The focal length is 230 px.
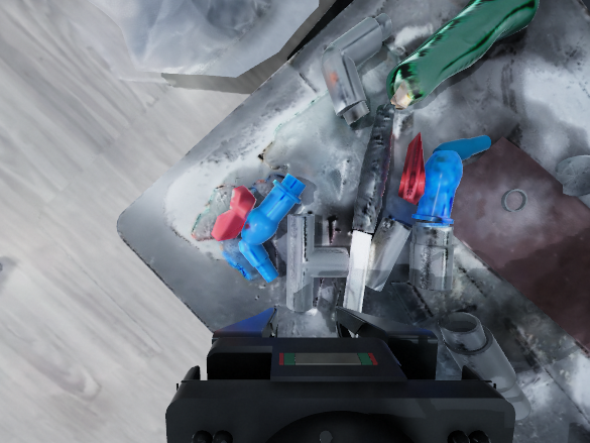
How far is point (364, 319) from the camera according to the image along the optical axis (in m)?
0.120

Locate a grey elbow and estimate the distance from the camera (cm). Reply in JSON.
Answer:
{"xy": [351, 101], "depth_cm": 18.1}

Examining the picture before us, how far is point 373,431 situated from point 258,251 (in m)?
0.146

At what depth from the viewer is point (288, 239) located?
198 mm

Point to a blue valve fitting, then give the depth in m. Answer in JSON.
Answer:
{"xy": [445, 175], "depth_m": 0.187}

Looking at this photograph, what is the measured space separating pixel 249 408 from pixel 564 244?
0.314 meters

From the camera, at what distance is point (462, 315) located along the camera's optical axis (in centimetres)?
22.3

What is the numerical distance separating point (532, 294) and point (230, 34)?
0.524 metres

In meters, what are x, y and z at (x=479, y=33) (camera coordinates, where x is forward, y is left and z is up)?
(0.184, -0.145, 0.148)

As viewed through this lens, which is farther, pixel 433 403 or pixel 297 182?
pixel 297 182

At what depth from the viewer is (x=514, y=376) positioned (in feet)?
0.671

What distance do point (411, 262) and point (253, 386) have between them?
18.2 cm

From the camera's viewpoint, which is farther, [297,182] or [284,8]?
[284,8]

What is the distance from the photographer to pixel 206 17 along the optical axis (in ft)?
1.123

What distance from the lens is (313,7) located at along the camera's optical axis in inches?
14.24

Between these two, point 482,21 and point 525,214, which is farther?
point 525,214

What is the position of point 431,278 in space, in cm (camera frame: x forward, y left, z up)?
(19.5, -11.3, -4.7)

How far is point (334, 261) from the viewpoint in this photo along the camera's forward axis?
0.194 metres

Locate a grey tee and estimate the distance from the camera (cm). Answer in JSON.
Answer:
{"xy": [317, 260], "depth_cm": 19.4}

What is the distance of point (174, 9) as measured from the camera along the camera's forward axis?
0.317 metres
